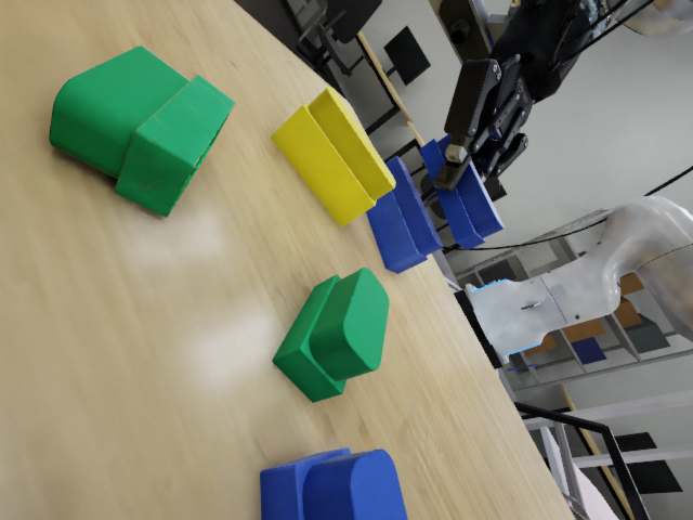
the green block at 329,334 est. width = 7.0cm
longest extent of the yellow block at 326,142 = 9.4cm
the yellow block at 326,142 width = 6.3cm
the yellow block at 326,142 camera range = 21.8cm
